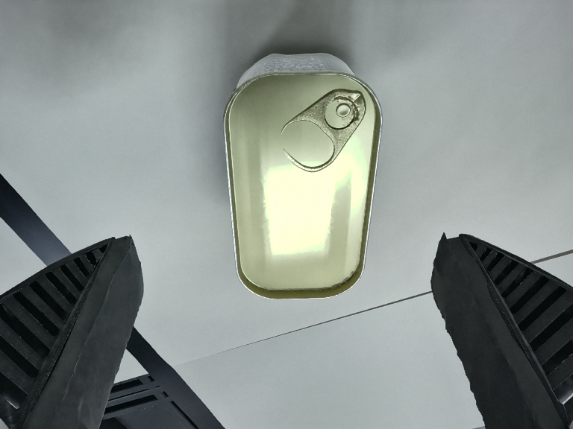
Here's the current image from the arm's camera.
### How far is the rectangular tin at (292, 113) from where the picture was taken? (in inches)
5.7 inches

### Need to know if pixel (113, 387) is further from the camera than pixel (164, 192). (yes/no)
yes

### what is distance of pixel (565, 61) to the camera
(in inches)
7.3 inches

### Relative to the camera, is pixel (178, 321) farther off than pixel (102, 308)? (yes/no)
yes

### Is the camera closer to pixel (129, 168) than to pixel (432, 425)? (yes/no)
yes

